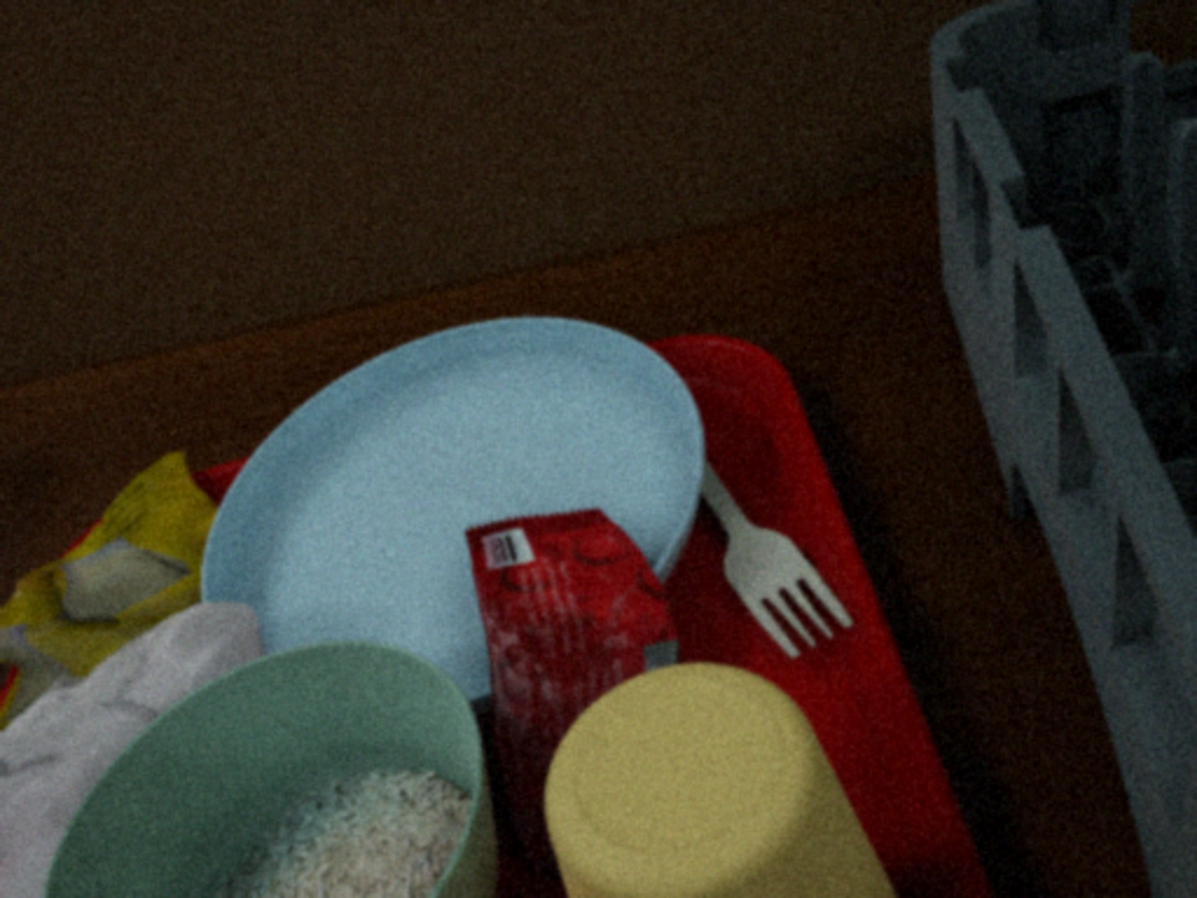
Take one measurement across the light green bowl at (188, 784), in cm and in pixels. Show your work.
Actual span ~ 10.7 cm
Opposite edges: (107, 769), (485, 769)
Apparent span = 485 - 107 = 378 px
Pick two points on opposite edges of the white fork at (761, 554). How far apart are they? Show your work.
Actual span ~ 2.4 cm
Opposite edges: (729, 580), (785, 536)
Apparent span = sqrt((785 - 729)**2 + (580 - 536)**2) = 71 px
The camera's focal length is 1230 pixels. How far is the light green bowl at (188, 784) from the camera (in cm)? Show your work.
Depth = focal length * actual span / apparent span = 1230 * 10.7 / 378 = 34.8 cm
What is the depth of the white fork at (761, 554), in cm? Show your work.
Depth = focal length * actual span / apparent span = 1230 * 2.4 / 71 = 41.6 cm
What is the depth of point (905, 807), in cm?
31.5
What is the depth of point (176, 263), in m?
0.629
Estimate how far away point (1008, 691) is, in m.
0.344
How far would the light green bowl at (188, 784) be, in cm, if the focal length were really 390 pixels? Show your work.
Depth = focal length * actual span / apparent span = 390 * 10.7 / 378 = 11.0 cm
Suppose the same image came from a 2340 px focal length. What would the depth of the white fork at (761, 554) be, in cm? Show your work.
Depth = focal length * actual span / apparent span = 2340 * 2.4 / 71 = 79.1 cm
